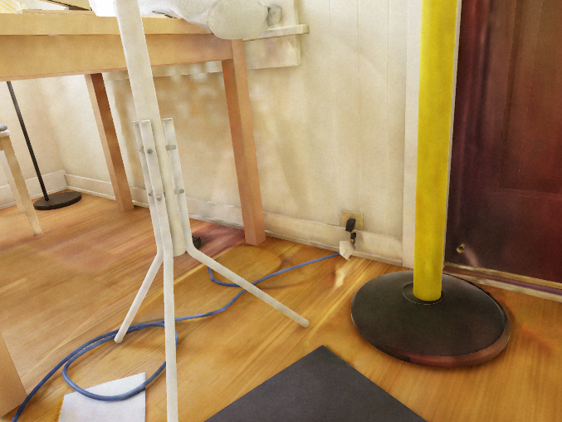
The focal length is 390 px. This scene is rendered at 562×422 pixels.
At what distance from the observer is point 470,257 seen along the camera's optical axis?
1078 millimetres

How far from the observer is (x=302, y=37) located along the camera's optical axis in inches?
44.15

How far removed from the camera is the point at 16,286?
1.289 m

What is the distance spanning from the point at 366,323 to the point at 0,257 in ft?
4.701

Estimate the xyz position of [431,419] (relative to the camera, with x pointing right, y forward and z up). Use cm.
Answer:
(26.8, 69.4, -37.2)

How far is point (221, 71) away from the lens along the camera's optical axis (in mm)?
1320

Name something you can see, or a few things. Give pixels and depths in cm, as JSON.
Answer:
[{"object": "floor lamp", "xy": [64, 201], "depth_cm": 204.0}, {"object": "white coat rack", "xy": [147, 139], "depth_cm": 66.1}, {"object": "barrier post", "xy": [456, 316], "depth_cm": 86.4}]

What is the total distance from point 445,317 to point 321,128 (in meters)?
0.639

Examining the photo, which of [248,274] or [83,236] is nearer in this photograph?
[248,274]

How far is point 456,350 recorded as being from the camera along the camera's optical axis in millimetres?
800

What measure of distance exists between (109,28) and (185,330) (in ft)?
2.391

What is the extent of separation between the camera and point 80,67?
81.3 centimetres

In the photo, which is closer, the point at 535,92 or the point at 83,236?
the point at 535,92

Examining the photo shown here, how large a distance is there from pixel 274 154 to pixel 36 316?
86.7cm

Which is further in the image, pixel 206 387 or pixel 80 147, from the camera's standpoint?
pixel 80 147

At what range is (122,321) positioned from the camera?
1054mm

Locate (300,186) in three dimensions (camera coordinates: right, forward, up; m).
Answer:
(0.068, 1.319, 0.084)

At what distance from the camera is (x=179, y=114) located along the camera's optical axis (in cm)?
154.8
